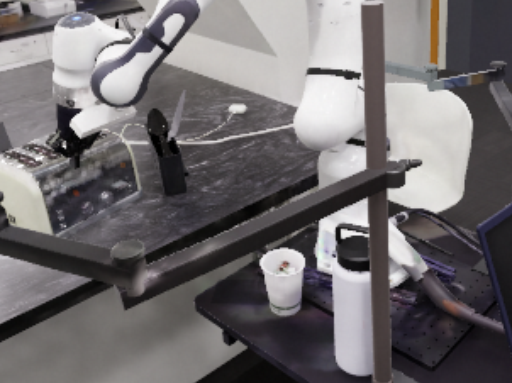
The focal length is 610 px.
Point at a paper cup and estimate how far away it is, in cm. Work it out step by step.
Position in the image: (290, 295)
Endpoints: (282, 249), (282, 314)
Size in the image = 314 - 249 = 65 px
True size: about 12.8 cm
Depth = focal length * true size / size in the image = 610 * 12.8 / 65 = 120.1 cm
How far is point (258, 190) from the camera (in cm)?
154.4
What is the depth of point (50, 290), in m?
1.218
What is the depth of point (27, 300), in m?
1.193
